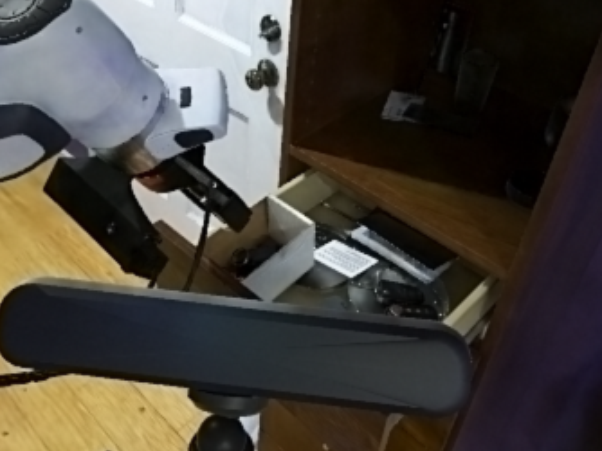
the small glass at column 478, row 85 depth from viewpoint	93.9 centimetres
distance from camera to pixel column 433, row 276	82.9 centimetres
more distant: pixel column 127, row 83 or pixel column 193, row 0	pixel column 193, row 0
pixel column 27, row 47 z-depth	39.4 centimetres
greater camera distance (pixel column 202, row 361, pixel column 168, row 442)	pixel column 168, row 442
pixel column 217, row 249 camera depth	81.6 centimetres
